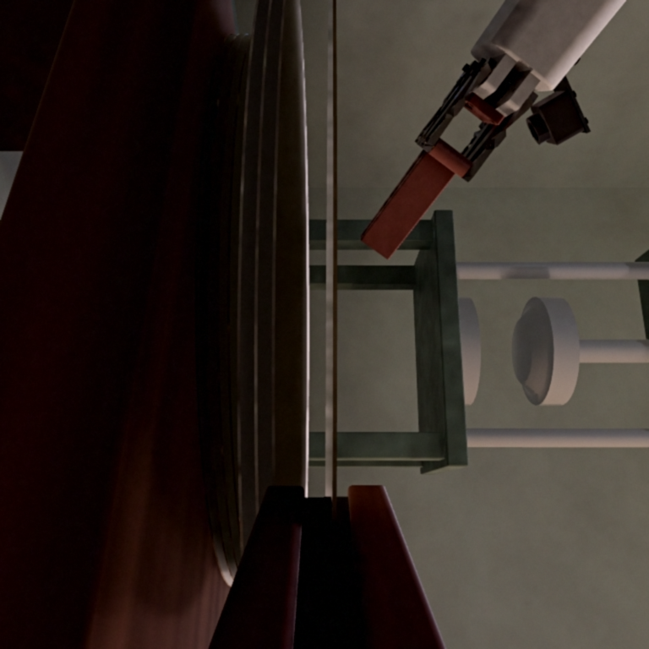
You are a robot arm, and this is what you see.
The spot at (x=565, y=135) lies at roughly 34 cm from the camera.
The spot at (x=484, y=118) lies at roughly 36 cm from the camera.
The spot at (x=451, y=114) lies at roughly 33 cm from the camera.
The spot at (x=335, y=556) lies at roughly 6 cm from the camera.
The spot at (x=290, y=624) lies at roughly 5 cm from the camera.
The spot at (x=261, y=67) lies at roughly 12 cm from the camera.
